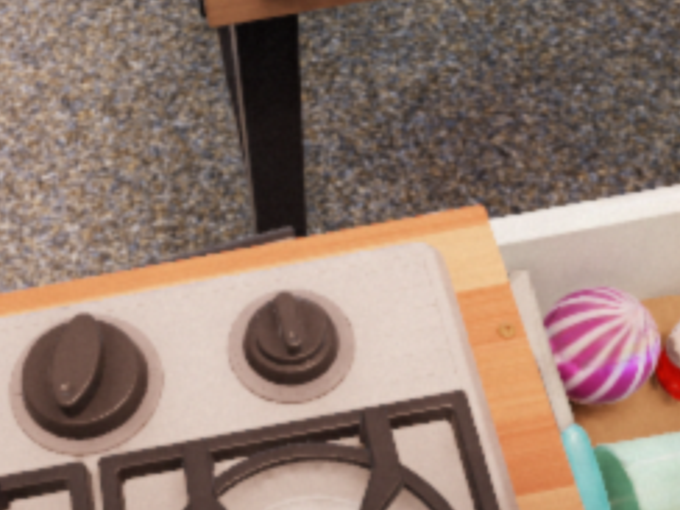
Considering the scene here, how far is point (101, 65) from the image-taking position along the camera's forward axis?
3.987 feet

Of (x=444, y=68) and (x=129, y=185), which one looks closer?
(x=129, y=185)

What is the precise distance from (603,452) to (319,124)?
737 millimetres

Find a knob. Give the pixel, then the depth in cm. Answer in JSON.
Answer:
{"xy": [68, 369], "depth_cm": 39.3}

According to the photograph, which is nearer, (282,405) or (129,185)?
(282,405)

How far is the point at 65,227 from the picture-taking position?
110.4cm

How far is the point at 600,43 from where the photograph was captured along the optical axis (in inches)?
48.20

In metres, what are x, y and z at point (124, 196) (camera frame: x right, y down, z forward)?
(-0.220, -0.059, 1.123)

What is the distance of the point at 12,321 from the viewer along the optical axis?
0.428 m

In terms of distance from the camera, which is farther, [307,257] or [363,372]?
[307,257]

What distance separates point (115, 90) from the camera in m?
1.196

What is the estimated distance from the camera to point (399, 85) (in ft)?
3.926

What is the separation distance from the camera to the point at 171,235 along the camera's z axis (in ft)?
3.601

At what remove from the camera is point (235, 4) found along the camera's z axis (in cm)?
54.4

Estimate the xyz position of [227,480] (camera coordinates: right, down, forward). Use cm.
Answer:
(-3.9, 7.8, 37.9)

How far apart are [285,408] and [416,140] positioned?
2.541 ft

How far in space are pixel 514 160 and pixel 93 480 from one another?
2.672ft

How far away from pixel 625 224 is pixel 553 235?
32 millimetres
